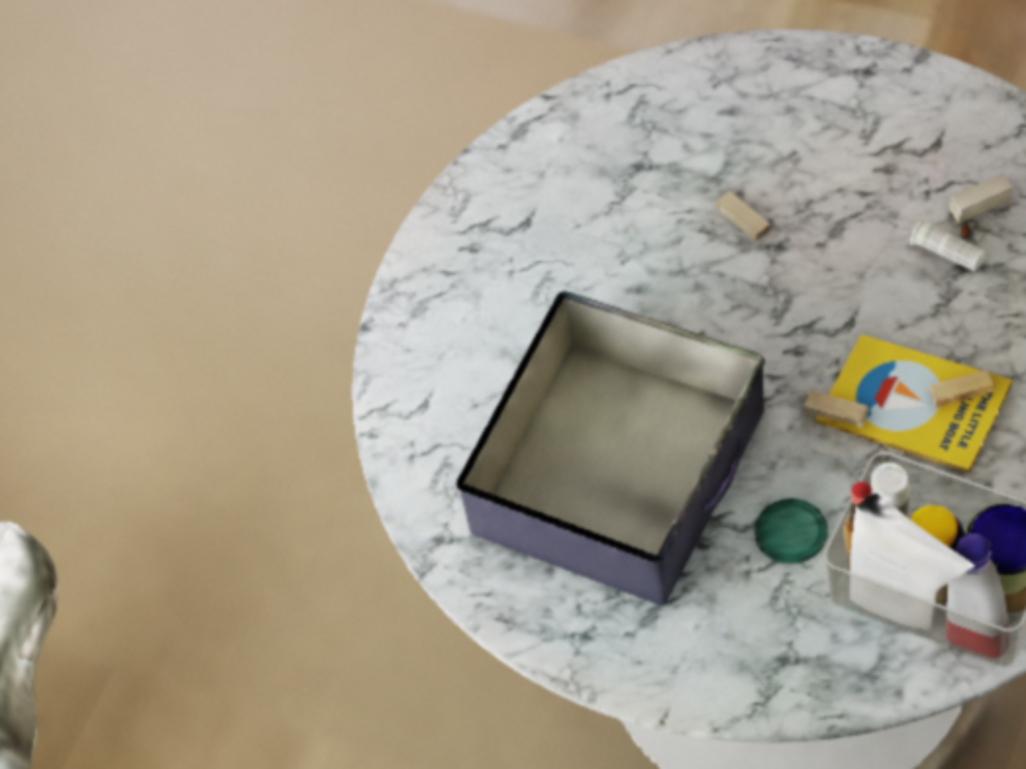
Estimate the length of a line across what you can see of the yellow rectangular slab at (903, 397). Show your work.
True size ≈ 19.7 cm
Edge pixels: (839, 376), (990, 426)
Apparent size = √((990 − 839)² + (426 − 376)²) = 159 px
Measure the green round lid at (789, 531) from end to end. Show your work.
True size ≈ 8.8 cm
Edge pixels: (753, 531), (827, 531)
Apparent size = 827 − 753 = 74 px
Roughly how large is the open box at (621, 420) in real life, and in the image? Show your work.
True size ≈ 32.5 cm
Edge pixels: (555, 566), (666, 323)
Apparent size = √((666 − 555)² + (566 − 323)²) = 267 px
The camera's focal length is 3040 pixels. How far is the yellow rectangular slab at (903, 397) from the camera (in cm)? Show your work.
Depth = focal length × true size / apparent size = 3040 × 19.7 / 159 = 376.7 cm
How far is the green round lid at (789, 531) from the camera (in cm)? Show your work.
Depth = focal length × true size / apparent size = 3040 × 8.8 / 74 = 361.5 cm
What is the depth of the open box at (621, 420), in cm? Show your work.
Depth = focal length × true size / apparent size = 3040 × 32.5 / 267 = 370.0 cm
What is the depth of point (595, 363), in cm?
377.5
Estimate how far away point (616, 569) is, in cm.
356.2
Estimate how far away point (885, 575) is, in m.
3.474
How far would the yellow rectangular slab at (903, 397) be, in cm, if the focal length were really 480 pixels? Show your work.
Depth = focal length × true size / apparent size = 480 × 19.7 / 159 = 59.5 cm
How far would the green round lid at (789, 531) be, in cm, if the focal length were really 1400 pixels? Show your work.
Depth = focal length × true size / apparent size = 1400 × 8.8 / 74 = 166.5 cm
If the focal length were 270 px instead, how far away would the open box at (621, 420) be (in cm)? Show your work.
Depth = focal length × true size / apparent size = 270 × 32.5 / 267 = 32.9 cm
